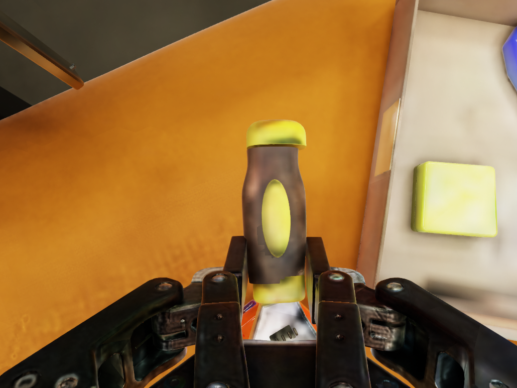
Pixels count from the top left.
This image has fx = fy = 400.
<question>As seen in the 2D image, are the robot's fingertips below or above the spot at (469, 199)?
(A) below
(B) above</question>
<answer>A</answer>
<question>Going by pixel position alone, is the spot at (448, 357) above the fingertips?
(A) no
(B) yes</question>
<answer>A</answer>
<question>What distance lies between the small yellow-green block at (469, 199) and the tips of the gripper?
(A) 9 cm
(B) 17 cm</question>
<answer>B</answer>
